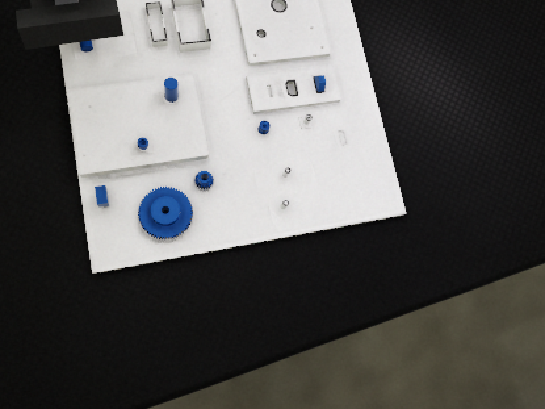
[INFO] pixel (122, 317) range from camera: 25.9 in
[INFO] lens-to-pixel (26, 203) distance: 26.4 in
[INFO] viewer distance to the white task board @ (193, 13): 29.5 in
[INFO] depth reading for the large blue gear @ (168, 221): 26.1 in
[INFO] pixel (532, 95) depth: 31.7 in
[INFO] pixel (67, 347) z distance from camera: 25.3 in
[INFO] point-to-point distance the white task board @ (193, 13)–the large blue gear @ (168, 221): 11.0 in
